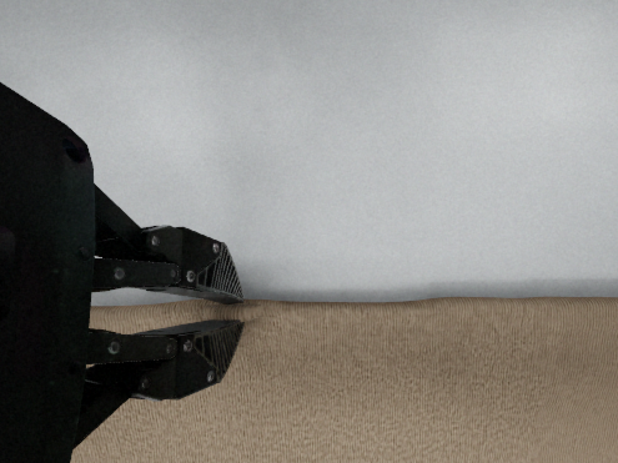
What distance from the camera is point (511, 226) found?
0.197 meters

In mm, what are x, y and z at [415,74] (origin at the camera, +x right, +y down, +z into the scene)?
(66, -92, 199)

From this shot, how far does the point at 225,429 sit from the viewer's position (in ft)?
0.646

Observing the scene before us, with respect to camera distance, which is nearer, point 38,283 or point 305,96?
point 38,283

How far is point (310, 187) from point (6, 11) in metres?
0.190

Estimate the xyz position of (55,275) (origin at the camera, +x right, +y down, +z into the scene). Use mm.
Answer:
(-50, 10, 67)

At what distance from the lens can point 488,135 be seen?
197 mm

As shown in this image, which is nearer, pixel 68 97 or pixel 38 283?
pixel 38 283

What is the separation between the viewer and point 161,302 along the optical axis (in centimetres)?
21.0

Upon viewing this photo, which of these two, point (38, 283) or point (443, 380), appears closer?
point (38, 283)

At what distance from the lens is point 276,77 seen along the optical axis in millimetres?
203

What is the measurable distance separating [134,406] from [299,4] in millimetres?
267

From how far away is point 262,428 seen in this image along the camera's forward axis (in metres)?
0.197

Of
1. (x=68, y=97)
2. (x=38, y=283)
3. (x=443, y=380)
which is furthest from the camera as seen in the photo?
(x=68, y=97)

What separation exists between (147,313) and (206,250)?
0.081m

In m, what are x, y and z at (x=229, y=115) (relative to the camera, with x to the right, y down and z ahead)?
(-0.045, -0.066, 0.205)

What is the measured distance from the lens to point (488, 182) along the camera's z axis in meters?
0.197

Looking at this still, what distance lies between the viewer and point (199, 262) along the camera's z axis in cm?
14.2

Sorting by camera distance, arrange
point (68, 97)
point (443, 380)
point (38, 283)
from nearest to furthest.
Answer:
point (38, 283) → point (443, 380) → point (68, 97)

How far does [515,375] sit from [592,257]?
97 millimetres

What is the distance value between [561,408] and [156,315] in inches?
11.02

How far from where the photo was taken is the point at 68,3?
0.208 meters

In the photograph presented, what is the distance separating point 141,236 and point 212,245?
43 mm
